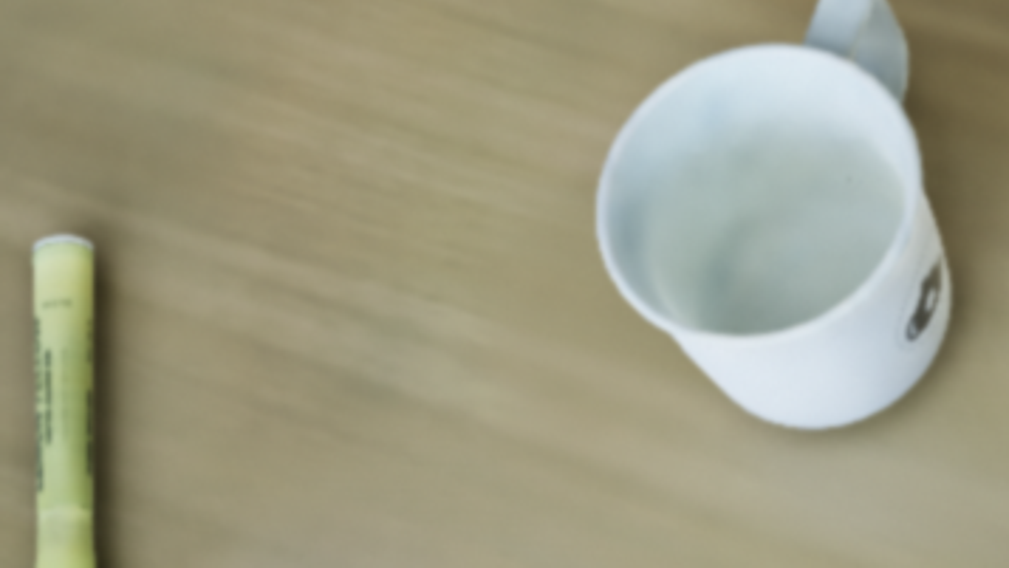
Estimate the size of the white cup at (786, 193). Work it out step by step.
Actual size: about 11.5 cm
Endpoints: (701, 61), (909, 386)
Size in pixels = sqrt((909 - 701)^2 + (386 - 61)^2) = 386 px
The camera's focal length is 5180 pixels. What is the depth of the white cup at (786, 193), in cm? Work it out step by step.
Distance from the camera = focal length * actual size / size in pixels = 5180 * 11.5 / 386 = 154.3 cm
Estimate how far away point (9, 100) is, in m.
1.653
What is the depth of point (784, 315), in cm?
154.9
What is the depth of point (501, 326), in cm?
157.5
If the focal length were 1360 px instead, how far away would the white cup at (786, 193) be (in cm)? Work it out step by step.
Distance from the camera = focal length * actual size / size in pixels = 1360 * 11.5 / 386 = 40.5 cm
